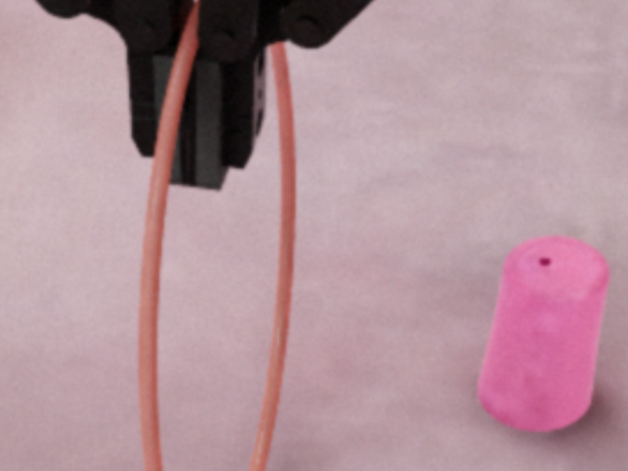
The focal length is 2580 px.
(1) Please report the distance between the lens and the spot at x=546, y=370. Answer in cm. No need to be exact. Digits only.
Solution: 67
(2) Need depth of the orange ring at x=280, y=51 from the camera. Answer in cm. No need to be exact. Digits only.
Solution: 65
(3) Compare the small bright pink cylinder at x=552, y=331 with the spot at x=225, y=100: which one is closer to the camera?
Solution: spot at x=225, y=100
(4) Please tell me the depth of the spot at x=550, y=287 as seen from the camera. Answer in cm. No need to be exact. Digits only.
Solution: 66
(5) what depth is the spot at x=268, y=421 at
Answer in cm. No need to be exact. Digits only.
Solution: 66
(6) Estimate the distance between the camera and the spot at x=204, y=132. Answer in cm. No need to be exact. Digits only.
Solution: 57
